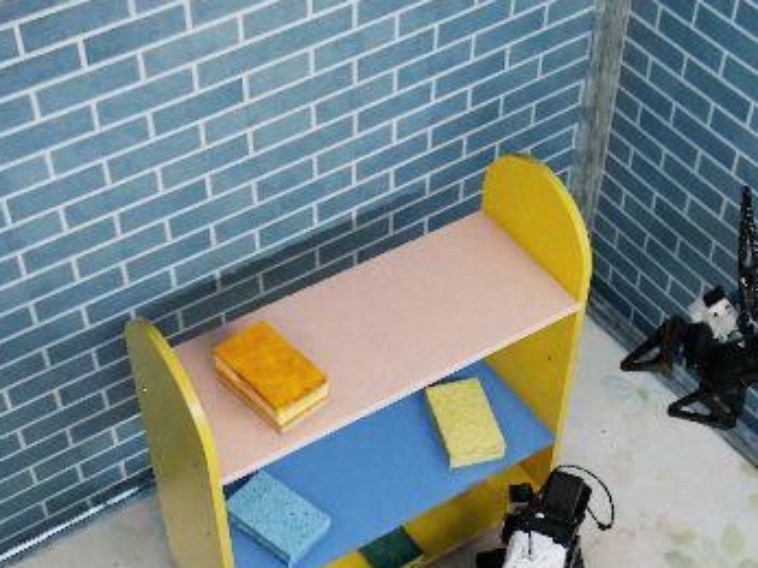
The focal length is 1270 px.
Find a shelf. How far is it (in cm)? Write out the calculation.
Location: (525, 330)
Edges: (161, 504), (582, 319)
Size in the image = √((582 - 161)² + (504 - 319)²) = 460 px
Physical size ≈ 56.7 cm
Distance = focal length · physical size / size in the image = 1270 · 56.7 / 460 = 156.5 cm
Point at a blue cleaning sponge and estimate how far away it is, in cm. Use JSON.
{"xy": [289, 518], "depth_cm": 160.7}
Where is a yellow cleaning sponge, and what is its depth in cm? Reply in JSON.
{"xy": [464, 442], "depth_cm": 167.6}
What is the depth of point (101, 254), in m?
1.54
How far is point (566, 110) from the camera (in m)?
1.88
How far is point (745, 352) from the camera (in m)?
1.36
